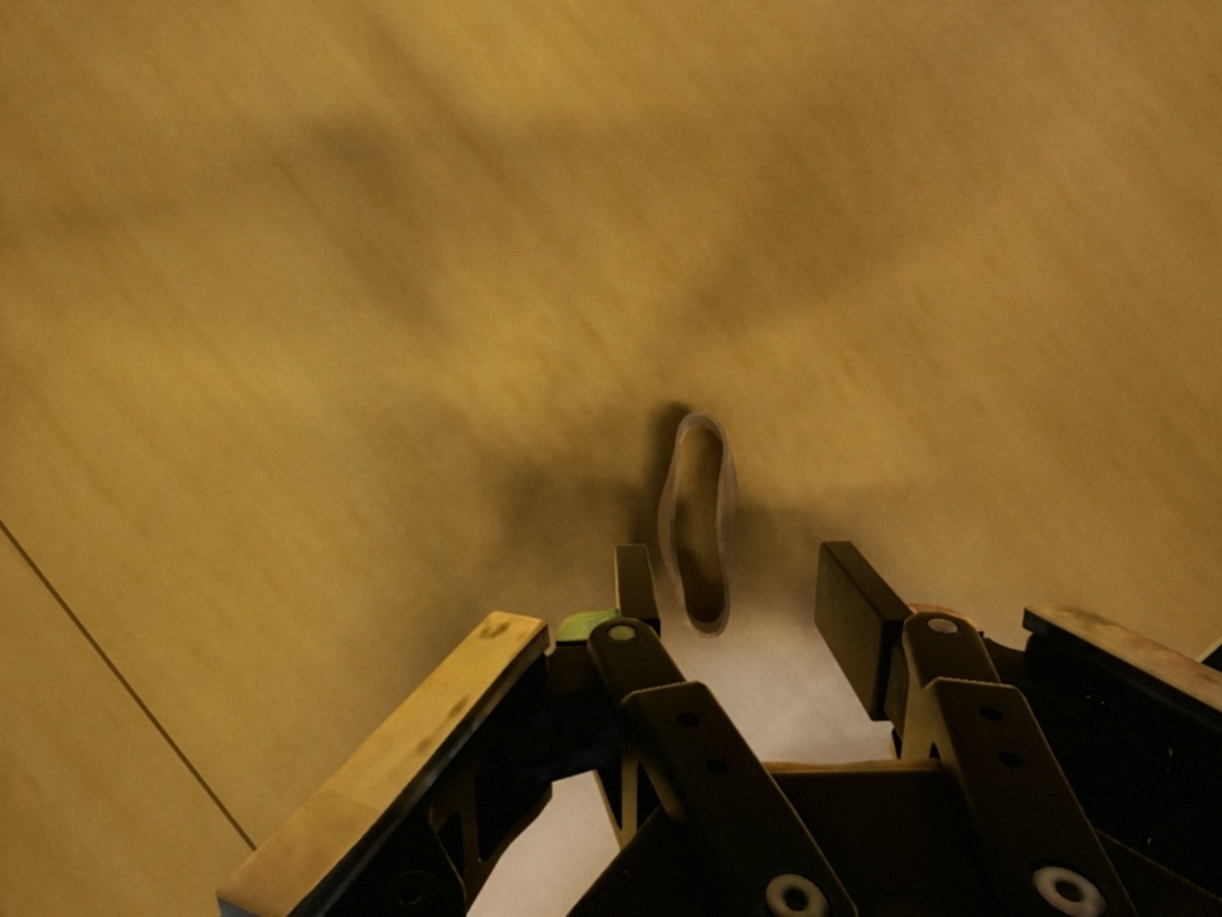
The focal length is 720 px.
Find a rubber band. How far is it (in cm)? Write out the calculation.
Position in the image: (667, 505)
Opposite edges: (690, 630), (704, 411)
Size in pixels = √((704 − 690)² + (630 − 411)²) = 219 px
Real size ≈ 5.2 cm
Distance = focal length × real size / size in pixels = 720 × 5.2 / 219 = 17.1 cm
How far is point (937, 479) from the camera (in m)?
0.185
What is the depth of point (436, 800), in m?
0.088
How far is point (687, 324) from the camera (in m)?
0.186
